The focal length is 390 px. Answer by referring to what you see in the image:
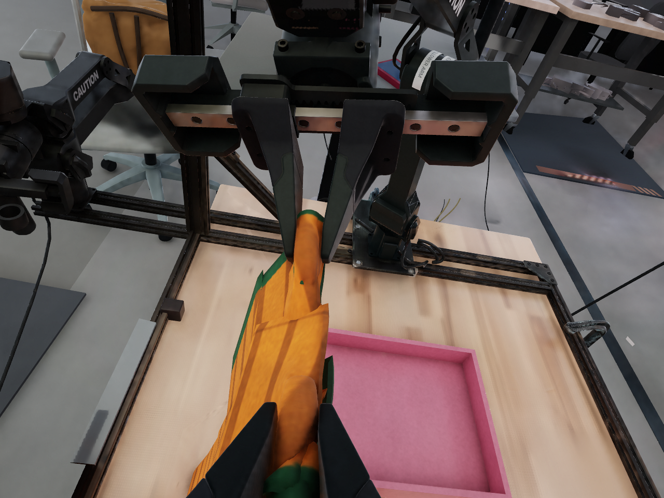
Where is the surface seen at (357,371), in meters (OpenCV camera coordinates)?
(0.040, 0.193, 0.615)

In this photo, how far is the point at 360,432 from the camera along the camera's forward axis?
54.9 cm

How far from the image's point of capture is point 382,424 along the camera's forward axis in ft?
1.85

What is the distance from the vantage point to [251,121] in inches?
7.60

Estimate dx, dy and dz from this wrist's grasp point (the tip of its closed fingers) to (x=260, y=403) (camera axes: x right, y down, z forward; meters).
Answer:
(-0.018, 0.007, 0.031)

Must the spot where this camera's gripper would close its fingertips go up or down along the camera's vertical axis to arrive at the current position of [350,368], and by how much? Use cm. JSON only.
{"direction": "down", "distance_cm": 13.3}

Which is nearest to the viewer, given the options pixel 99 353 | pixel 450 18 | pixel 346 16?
pixel 346 16

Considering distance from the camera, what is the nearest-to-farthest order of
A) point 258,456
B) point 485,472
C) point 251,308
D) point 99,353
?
point 258,456
point 251,308
point 485,472
point 99,353

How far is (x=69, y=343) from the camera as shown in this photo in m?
1.37

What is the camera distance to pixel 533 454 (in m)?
0.58

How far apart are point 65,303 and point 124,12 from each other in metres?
1.11

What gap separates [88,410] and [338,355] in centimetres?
104.2

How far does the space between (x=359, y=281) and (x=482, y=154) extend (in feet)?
1.81

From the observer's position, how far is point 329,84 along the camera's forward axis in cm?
21.3

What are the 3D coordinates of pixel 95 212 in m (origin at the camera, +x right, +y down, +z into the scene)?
(-0.438, -0.067, 0.723)

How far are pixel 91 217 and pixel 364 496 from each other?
30.65 inches

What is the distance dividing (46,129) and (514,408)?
85.2cm

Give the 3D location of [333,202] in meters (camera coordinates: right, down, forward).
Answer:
(0.001, -0.022, 0.184)

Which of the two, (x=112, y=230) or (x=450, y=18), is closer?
(x=450, y=18)

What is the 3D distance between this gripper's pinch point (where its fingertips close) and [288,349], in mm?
41

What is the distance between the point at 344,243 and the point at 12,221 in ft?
1.77

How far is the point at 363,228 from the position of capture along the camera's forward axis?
83.2 cm

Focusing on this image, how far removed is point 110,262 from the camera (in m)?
1.65

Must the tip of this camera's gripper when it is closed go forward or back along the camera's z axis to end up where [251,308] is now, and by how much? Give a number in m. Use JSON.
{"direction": "forward", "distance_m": 0.119}

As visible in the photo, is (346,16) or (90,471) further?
(90,471)

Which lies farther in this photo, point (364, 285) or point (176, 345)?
point (364, 285)

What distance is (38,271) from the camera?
1553 millimetres
